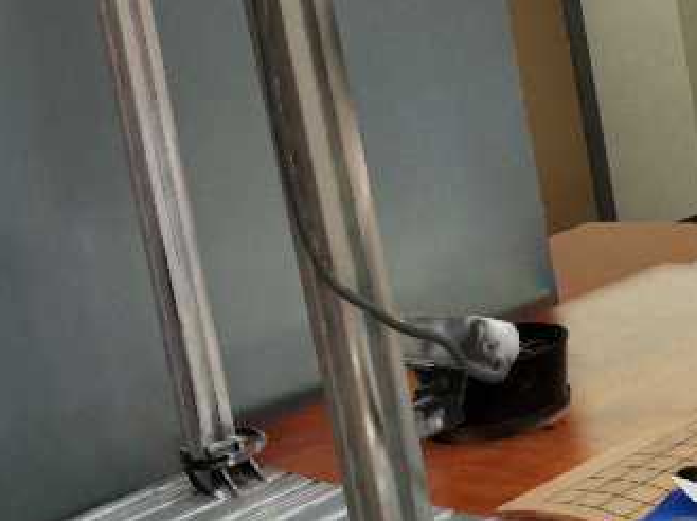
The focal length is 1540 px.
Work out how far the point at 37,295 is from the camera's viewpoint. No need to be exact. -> ~1.2 m
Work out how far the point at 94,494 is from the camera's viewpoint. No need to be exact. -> ~1.2 m
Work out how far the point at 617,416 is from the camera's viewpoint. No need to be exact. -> ~1.2 m
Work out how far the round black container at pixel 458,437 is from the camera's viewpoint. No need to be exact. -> ~1.2 m
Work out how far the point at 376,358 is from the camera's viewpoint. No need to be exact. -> ~0.7 m
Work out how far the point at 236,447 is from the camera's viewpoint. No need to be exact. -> ~1.2 m
